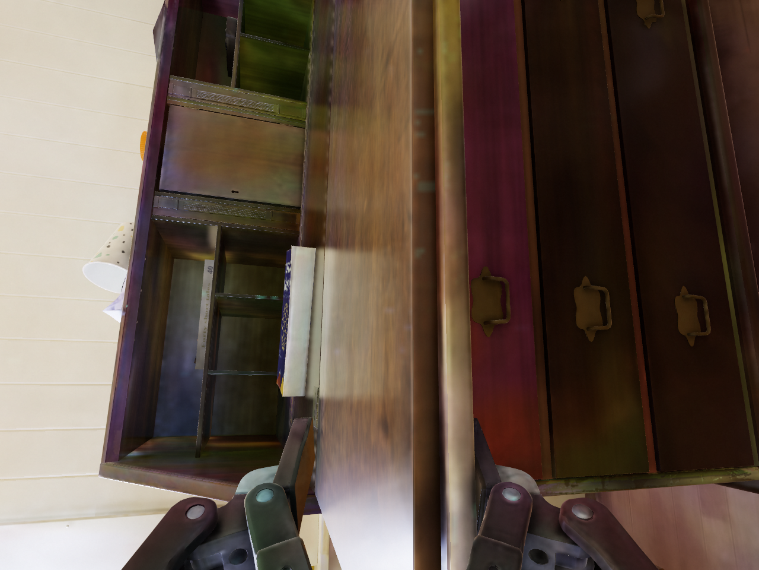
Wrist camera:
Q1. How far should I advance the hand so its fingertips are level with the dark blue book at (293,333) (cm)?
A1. Around 35.2 cm forward.

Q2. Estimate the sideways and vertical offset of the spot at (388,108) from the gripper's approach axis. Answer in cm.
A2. The in-plane displacement from the gripper axis to the spot at (388,108) amounts to 0.2 cm to the right and 12.9 cm up.

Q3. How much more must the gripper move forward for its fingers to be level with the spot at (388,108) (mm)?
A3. 80 mm or so.

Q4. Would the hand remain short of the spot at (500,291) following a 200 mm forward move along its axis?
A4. Yep.

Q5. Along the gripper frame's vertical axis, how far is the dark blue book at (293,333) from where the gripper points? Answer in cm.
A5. The gripper should go 11.2 cm down.

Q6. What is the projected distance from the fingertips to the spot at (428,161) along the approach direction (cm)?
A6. 2.5 cm.

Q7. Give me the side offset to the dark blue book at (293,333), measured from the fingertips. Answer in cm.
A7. Probably 11.0 cm to the left.

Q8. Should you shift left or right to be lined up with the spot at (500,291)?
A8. right

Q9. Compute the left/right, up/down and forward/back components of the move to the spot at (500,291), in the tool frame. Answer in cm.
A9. It's 15.0 cm to the right, 6.3 cm down and 37.1 cm forward in the gripper's frame.

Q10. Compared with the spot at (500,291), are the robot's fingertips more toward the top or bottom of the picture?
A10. The robot's fingertips are nearer the bottom of the picture than the spot at (500,291).

